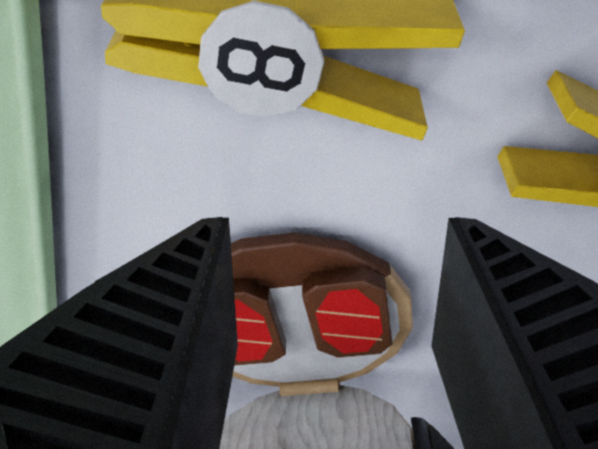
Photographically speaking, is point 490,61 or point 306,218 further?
point 306,218

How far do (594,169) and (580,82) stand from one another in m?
0.03

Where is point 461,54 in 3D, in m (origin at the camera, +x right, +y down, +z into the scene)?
(0.040, -0.042, 0.145)

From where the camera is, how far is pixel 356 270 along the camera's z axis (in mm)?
186

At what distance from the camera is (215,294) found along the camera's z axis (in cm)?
8.3

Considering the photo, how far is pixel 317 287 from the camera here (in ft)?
0.60

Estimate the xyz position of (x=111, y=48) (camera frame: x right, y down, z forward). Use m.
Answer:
(-0.040, -0.037, 0.125)

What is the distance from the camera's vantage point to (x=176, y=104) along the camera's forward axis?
0.16m

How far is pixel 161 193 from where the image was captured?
0.18m

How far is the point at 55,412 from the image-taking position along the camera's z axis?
0.204ft

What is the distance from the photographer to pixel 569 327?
0.07m

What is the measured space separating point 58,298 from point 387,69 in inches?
5.77

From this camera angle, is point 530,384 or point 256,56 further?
point 256,56

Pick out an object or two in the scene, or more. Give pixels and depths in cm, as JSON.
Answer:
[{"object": "peg", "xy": [582, 177], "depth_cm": 15.5}]

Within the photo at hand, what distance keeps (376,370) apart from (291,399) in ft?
0.13

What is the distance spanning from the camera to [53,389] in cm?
6.3

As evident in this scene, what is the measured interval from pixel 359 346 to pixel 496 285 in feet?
0.43

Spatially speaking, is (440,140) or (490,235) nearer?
(490,235)
